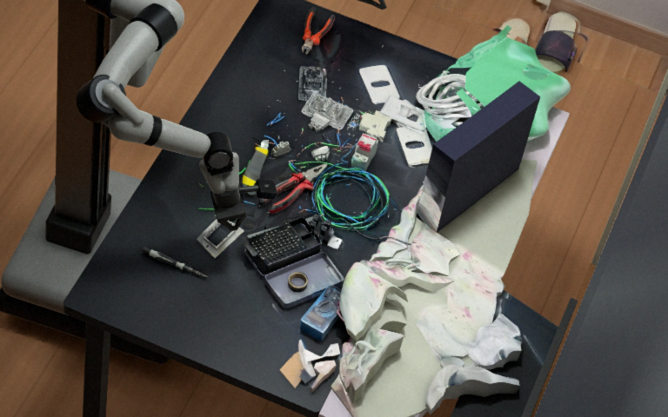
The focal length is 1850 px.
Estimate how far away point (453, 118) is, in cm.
450.2
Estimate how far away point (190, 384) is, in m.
4.927
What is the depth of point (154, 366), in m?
4.948
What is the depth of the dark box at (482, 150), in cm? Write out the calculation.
Physical size ≈ 34.6 cm
Opposite edges: (419, 200), (536, 109)
Size in the image = √((536 - 419)² + (200 - 109)²) = 148 px
Distance from the camera = focal length · physical size / size in the image = 1850 · 34.6 / 148 = 432.5 cm
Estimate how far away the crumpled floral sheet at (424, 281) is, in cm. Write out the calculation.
Physical size ≈ 32.8 cm
Opposite edges: (361, 259), (495, 306)
Size in the image = √((495 - 361)² + (306 - 259)²) = 142 px
Distance from the camera = focal length · physical size / size in the image = 1850 · 32.8 / 142 = 427.3 cm
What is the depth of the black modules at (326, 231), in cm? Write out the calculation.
Physical size ≈ 9.4 cm
Opposite edges: (314, 215), (338, 248)
Size in the image = √((338 - 314)² + (248 - 215)²) = 41 px
Distance from the camera = focal length · physical size / size in the image = 1850 · 9.4 / 41 = 424.1 cm
